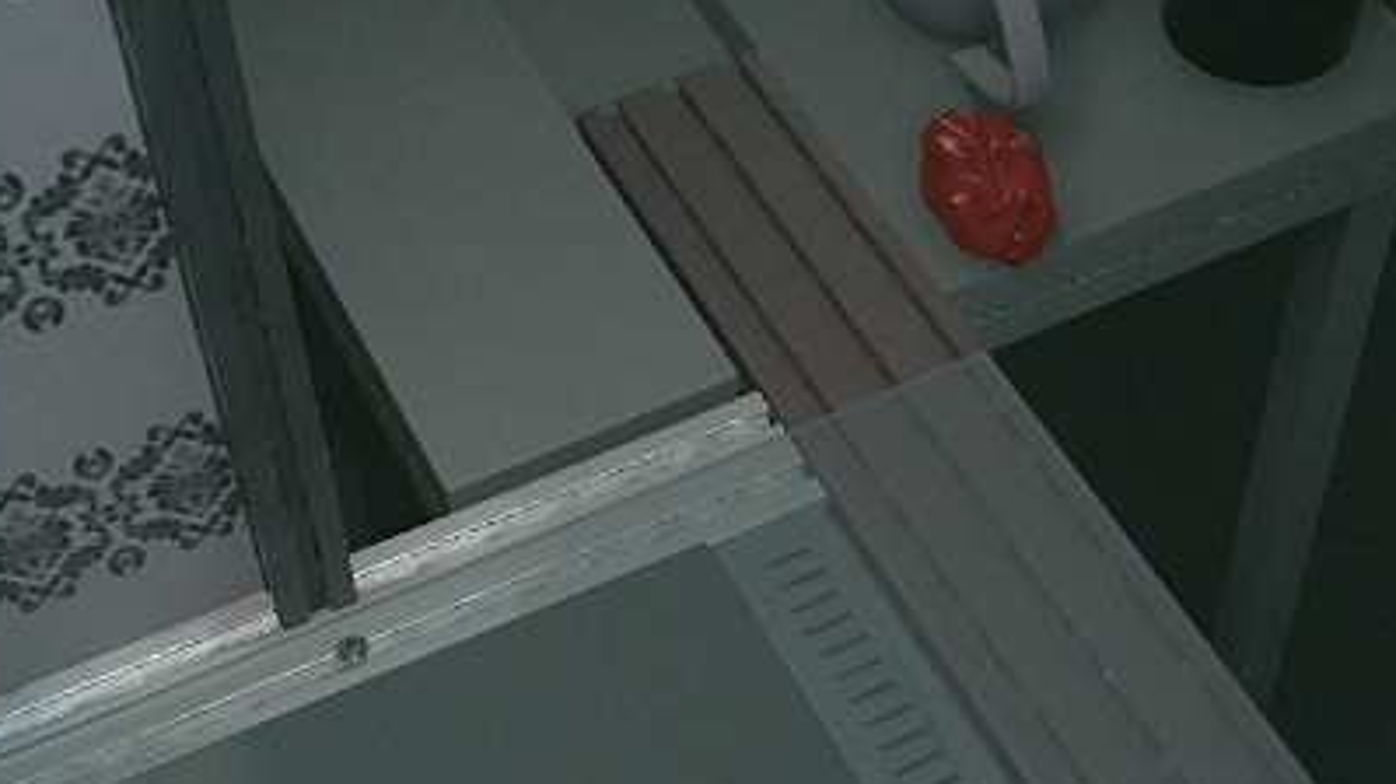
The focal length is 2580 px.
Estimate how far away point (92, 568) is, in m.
0.92
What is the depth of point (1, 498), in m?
0.88
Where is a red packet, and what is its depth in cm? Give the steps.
Position in the image: (963, 183)
Opposite edges: (990, 112), (990, 258)
Span in pixels = 258 − 112 = 146 px
True span ≈ 6.1 cm
Depth = focal length × true span / span in pixels = 2580 × 6.1 / 146 = 107.8 cm
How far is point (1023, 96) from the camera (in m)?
1.05
